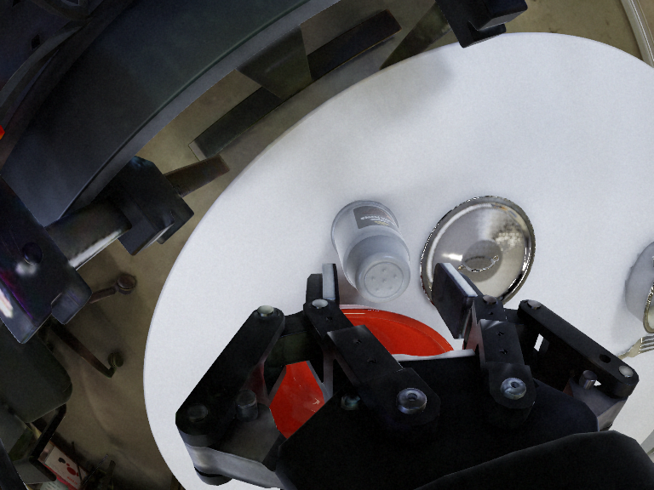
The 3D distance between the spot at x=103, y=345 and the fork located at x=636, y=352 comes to 159.6 cm.
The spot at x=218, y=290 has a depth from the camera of 24.1 cm.
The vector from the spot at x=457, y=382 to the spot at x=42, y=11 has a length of 17.4 cm.
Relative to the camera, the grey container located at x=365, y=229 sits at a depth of 17.8 cm.
